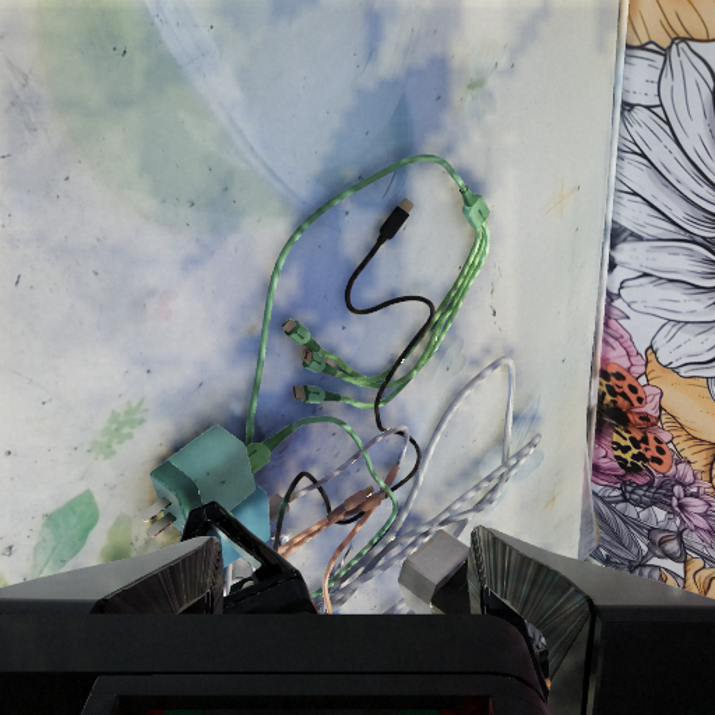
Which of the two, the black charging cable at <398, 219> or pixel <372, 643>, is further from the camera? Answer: Probably the black charging cable at <398, 219>.
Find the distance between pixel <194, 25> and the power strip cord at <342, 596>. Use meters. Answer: Around 0.42 m.
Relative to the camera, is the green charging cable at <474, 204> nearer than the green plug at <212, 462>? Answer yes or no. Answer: No.
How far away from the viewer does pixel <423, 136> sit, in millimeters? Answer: Depth: 452 mm.
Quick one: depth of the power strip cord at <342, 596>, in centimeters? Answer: I'd say 61 cm.
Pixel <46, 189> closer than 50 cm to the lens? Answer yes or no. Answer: Yes.
